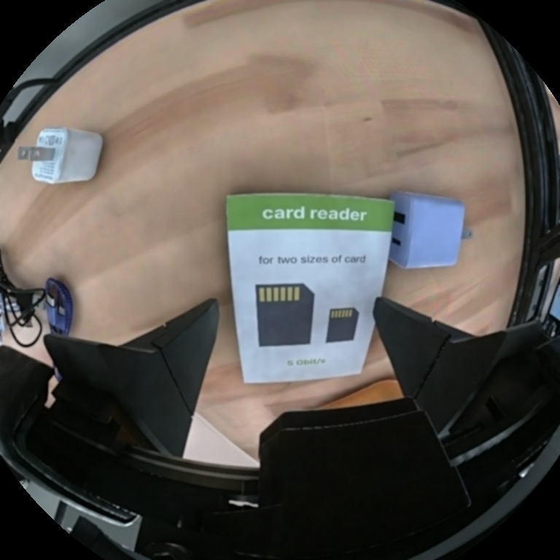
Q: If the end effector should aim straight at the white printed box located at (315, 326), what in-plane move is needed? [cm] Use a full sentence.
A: For a straight-on approach to the white printed box, shift the end effector 1.1 centimetres right and 1.4 centimetres down.
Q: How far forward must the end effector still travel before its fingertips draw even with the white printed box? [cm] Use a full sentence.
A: Depth-wise, along the approach, the white printed box lies in front of the fingers by 0.6 centimetres.
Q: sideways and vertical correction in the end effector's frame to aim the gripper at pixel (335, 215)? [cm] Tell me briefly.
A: Move the gripper 1.7 centimetres right and 4.6 centimetres up.
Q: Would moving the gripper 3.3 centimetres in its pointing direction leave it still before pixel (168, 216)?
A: No
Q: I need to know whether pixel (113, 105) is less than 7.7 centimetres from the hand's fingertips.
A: No
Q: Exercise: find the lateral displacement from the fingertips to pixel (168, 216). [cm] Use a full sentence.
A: The left/right gap between the gripper fingers and pixel (168, 216) measures 6.6 centimetres left.
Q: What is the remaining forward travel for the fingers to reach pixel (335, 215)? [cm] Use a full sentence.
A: Along the tool axis, pixel (335, 215) sits beyond the tool tip by 0.6 centimetres.
